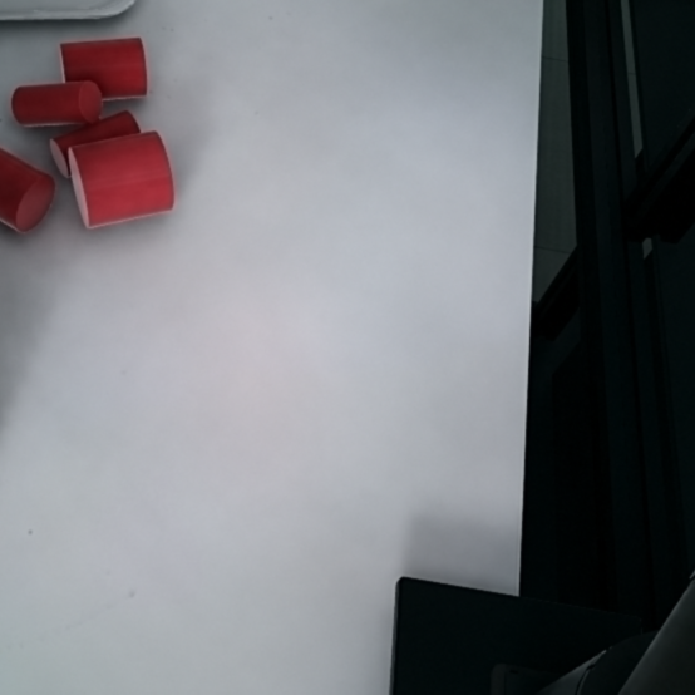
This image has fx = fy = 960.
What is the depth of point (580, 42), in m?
0.700
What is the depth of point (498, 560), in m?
0.469
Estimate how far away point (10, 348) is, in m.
0.507
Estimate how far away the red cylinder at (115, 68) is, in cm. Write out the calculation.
True size: about 4.9 cm
Edges: (62, 73), (145, 66)
Apparent size = sqrt((145 - 62)^2 + (73 - 66)^2) = 83 px
Depth = focal length * true size / apparent size = 960 * 4.9 / 83 = 56.7 cm
